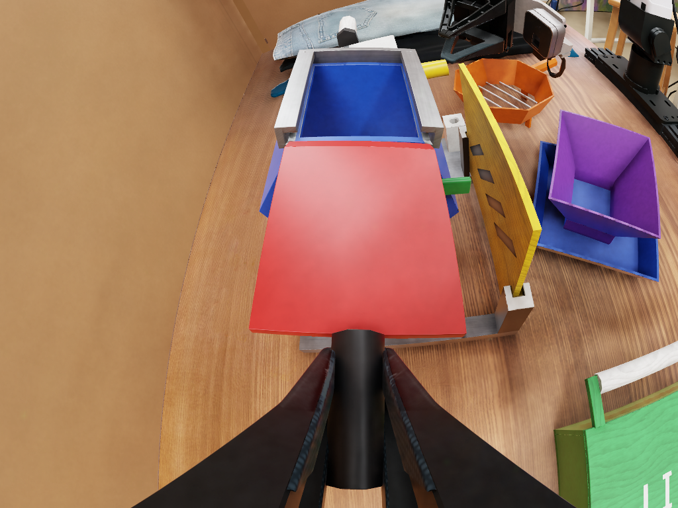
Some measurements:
Could you work out the full three-part move from my fingertips to the hopper located at 580,152? Answer in a sentence. -> Travel 10.0 inches to the right, 2.4 inches up and 9.3 inches forward.
how far is the yellow slotted panel located at 489,166 off the gripper centerline, left or right? Tell me briefly. -> 4.0 inches to the right.
Vertically, in the gripper's view, how far is the yellow slotted panel located at 489,166 from the jaws' center line? Tell me briefly. -> Estimate: 1.6 inches up.
How far ahead of your fingertips is the yellow slotted panel located at 489,166, counting only the way the gripper faces? Answer in a sentence. -> That'd be 6.3 inches.
